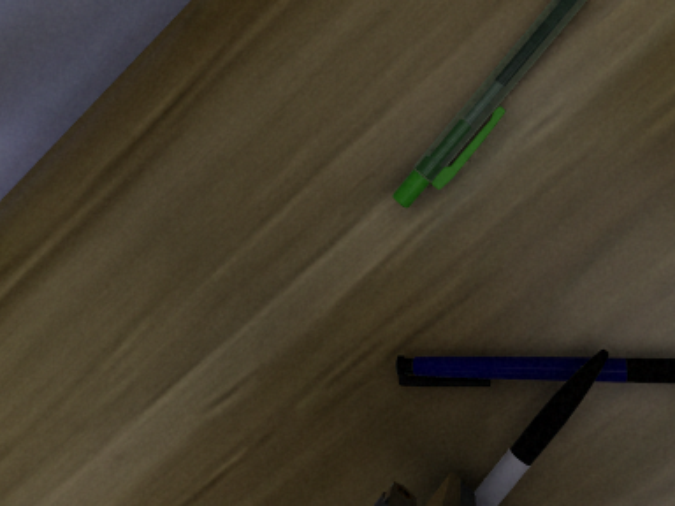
| Distance (the blue pen @ (x=473, y=375), the green ballpoint pen @ (x=436, y=155)) | 9.2 cm |
| nearer item, the white pen @ (x=507, y=471) vs the spot at pixel (x=225, y=368) | The white pen @ (x=507, y=471) |
| the blue pen @ (x=473, y=375) camera range | 32.1 cm |
| distance from camera to the spot at pixel (x=538, y=123) | 32.0 cm |
| camera depth of the spot at pixel (x=44, y=188) | 38.5 cm |
| the spot at pixel (x=299, y=227) observed depth | 34.9 cm |
